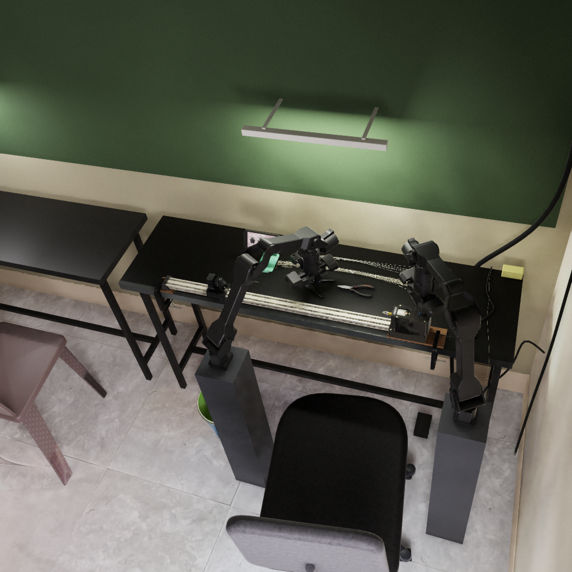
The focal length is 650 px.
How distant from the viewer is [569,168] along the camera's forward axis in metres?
1.92

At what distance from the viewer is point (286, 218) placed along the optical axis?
2.53 meters

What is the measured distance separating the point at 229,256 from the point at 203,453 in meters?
0.93

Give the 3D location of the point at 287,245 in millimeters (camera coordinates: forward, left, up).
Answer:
(2041, -6, 128)

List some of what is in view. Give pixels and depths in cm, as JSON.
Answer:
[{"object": "aluminium rail", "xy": [356, 316], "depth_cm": 219.4}, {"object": "black rectangular box", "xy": [422, 432], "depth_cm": 275.4}, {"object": "office chair seat", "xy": [354, 480], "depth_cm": 219.6}]

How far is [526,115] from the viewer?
73.90 inches

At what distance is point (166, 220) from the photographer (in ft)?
8.82

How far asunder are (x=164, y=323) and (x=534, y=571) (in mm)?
2011

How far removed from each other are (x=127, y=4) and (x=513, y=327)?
1.62 meters

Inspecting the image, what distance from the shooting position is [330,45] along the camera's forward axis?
1918 mm

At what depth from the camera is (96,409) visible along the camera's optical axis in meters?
3.06

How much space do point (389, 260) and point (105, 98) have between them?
3.939ft

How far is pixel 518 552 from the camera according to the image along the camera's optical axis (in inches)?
86.46

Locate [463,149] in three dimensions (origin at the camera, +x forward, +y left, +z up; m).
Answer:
(2.031, -0.558, 0.429)

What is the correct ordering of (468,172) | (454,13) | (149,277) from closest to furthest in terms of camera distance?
1. (454,13)
2. (468,172)
3. (149,277)

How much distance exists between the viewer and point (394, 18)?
1793 mm

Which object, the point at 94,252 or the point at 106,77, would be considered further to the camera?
the point at 94,252

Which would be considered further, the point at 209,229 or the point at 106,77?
the point at 209,229
